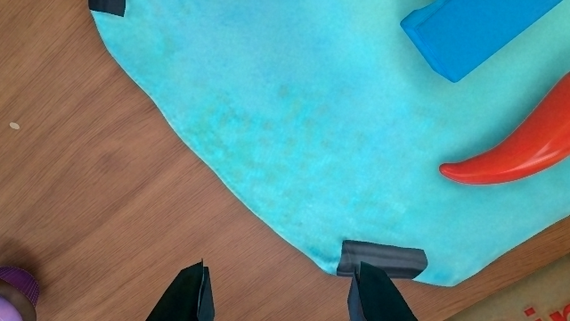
Query: Tell me the distance from the viewpoint to the red chili pepper located at (546, 145).
Result: 18.3cm
Query: Determine whether the spot at (419, 166) is positioned at a distance of less than 40cm from the camera.
Result: yes
Query: distance camera the spot at (170, 281)
Result: 24.9cm
Query: I'd like the distance from the camera to the spot at (286, 115).
Result: 20.5cm
Query: How far is the spot at (195, 207) away from the red chili pepper located at (546, 145)?
Result: 18.0cm
Query: Find the real distance, not the image one, between the spot at (419, 166) and the spot at (170, 281).
Result: 16.5cm
Query: How far away does the spot at (217, 177) sit from the point where this was shot?
Result: 22.1cm
Query: Give the depth of the spot at (351, 119) relative to the camera.
Result: 20.5cm
